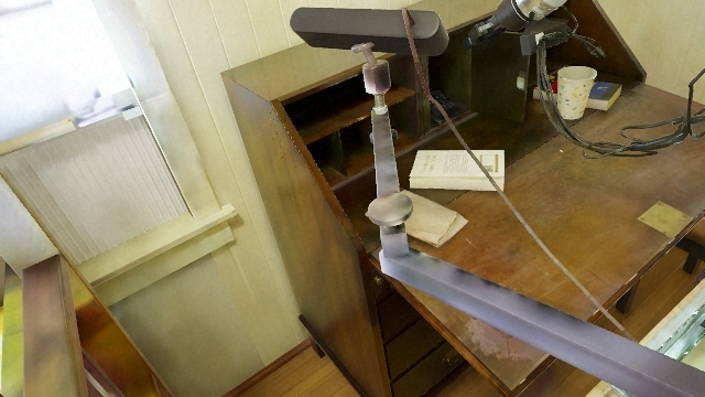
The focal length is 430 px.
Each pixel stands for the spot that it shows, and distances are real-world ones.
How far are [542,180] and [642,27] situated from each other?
1046 mm

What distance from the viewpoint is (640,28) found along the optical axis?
1555 millimetres

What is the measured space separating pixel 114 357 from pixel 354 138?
74.3cm

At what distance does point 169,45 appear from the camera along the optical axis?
3.137 feet

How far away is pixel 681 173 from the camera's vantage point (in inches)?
36.34

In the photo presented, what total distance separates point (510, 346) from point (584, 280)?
19.5 cm

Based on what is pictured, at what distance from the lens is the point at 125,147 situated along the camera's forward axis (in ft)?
3.40

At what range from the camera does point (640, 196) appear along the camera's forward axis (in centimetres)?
88.2

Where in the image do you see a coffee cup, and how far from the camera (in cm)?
(568,95), 105.9 cm

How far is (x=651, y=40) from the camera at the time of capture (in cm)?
154.3

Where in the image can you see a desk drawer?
(403, 342)

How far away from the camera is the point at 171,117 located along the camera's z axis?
1005 millimetres

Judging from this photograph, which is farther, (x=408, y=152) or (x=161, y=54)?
(x=408, y=152)

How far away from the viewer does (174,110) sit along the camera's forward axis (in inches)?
39.48

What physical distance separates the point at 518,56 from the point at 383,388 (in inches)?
34.47

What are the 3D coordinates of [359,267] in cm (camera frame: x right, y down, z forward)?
(1.4, 13.2, 83.1)

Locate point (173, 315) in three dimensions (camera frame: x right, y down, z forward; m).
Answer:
(-0.521, 0.341, 1.257)

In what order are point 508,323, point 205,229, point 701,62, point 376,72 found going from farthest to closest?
point 701,62, point 205,229, point 376,72, point 508,323

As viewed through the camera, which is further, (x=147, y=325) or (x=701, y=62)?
(x=701, y=62)
